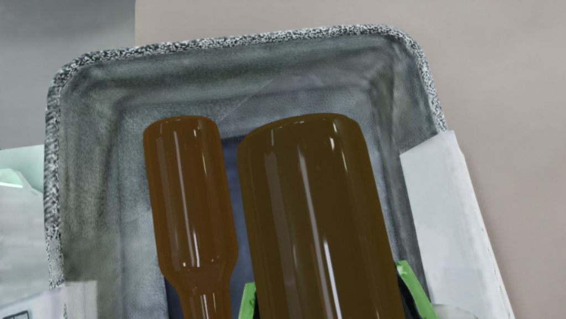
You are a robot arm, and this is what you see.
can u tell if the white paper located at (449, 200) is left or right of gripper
right

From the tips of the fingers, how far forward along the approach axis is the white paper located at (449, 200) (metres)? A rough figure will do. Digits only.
0.06

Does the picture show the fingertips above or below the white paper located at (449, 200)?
below

